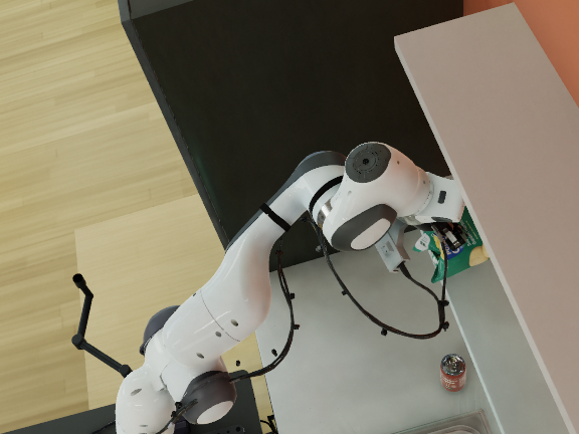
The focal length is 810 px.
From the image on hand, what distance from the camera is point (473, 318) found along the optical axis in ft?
4.865

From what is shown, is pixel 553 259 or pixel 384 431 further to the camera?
pixel 384 431

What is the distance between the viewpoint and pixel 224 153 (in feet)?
5.838

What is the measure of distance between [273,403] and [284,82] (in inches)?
32.02

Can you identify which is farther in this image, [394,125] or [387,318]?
[387,318]

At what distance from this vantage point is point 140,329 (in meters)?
3.177

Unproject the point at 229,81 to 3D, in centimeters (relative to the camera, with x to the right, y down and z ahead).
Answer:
(-11.9, -27.0, 161.3)

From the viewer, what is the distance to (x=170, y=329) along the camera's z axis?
1.299 metres

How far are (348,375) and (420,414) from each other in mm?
199

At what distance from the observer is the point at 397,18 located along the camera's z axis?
1585 millimetres

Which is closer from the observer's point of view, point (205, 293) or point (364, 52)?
point (205, 293)

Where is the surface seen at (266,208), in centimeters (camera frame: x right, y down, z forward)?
(-3.7, -1.4, 132.6)

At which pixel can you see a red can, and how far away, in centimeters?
(448, 364), 187.5 centimeters

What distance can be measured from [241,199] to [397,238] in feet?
2.177

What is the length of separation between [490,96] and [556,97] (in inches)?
3.64

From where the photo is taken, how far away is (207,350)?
1.286 meters

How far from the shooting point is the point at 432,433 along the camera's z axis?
74.55 inches

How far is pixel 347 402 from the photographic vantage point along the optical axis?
1.970m
